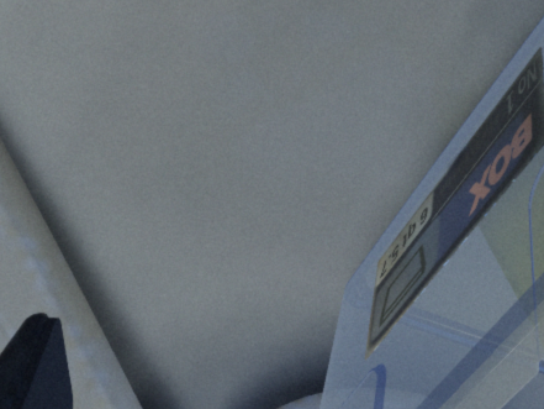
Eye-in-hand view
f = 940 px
[request] Say the depth of point (474, 187). Answer in centimetres. Round it.
[reply] Measured from the camera, point (474, 187) is 22 cm away.
[request] Next: point (49, 8) or point (301, 310), which is closer to the camera?
[reply] Checking point (49, 8) against point (301, 310), the one with less depth is point (49, 8).
[request] What depth does the camera see point (534, 3) at? Answer in centimetres. Round it.
[reply] The depth of point (534, 3) is 24 cm.
[request] Depth of point (378, 271) from the viewer? Answer in centimetres. Round it.
[reply] The picture puts point (378, 271) at a depth of 27 cm.
[request] Estimate the true distance between point (148, 408) and point (534, 3). Answer in centimetres. Round it.
[reply] Between point (148, 408) and point (534, 3), the distance is 21 cm.
[request] In terms of depth, which comes first from the camera: point (148, 408) or point (459, 20)?
[reply] Depth-wise, of point (148, 408) and point (459, 20), the nearer is point (459, 20).
